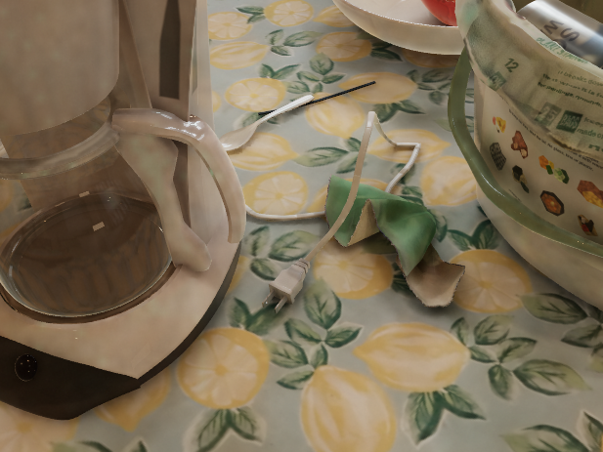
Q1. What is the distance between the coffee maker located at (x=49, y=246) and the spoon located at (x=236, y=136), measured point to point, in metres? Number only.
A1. 0.337

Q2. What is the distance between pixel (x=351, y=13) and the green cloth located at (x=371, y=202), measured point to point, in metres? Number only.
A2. 0.317

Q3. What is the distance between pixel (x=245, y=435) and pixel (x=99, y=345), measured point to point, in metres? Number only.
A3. 0.126

